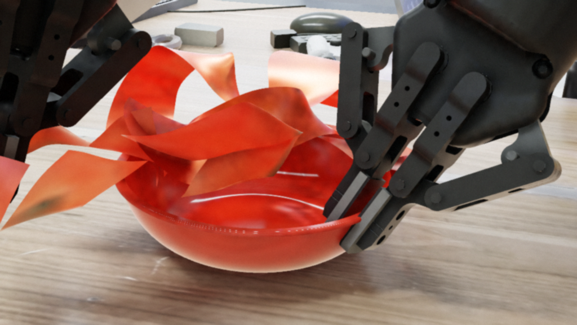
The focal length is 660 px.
- Distance of the red ribbon at <230, 139> from the lens? Use cm. Return JSON.
- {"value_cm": 32.3}
- Distance of the black adapter at <278, 42> from the lens? Use cm. Return JSON.
- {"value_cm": 103.4}
- Distance of the spot at <512, 319> from the lens? Use cm. Return JSON.
- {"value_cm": 33.1}
- Distance of the grey block at <194, 33> from the lens? Use cm. Return JSON.
- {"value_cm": 103.0}
- Distance of the spot at <428, 97> from the lens? Use cm. Return JSON.
- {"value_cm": 31.6}
- Distance of the spot at <251, 115> from the lens? Use cm. Return JSON.
- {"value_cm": 32.0}
